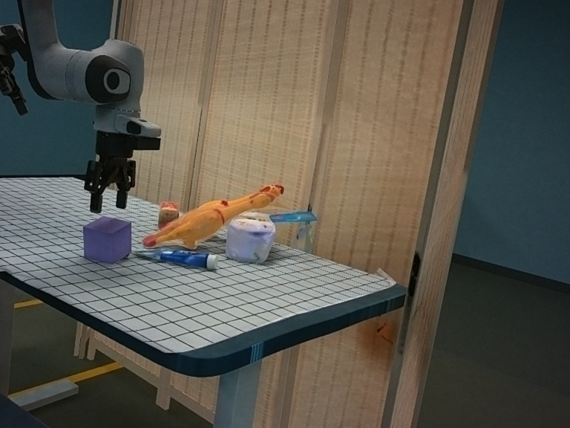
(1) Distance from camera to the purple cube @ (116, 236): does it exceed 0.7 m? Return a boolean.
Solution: true
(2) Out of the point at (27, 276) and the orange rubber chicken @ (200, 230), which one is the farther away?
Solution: orange rubber chicken @ (200, 230)
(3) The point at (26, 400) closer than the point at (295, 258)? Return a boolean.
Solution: false
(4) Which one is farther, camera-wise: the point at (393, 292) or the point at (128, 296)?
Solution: point at (393, 292)
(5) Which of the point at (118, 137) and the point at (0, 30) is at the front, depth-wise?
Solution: point at (118, 137)
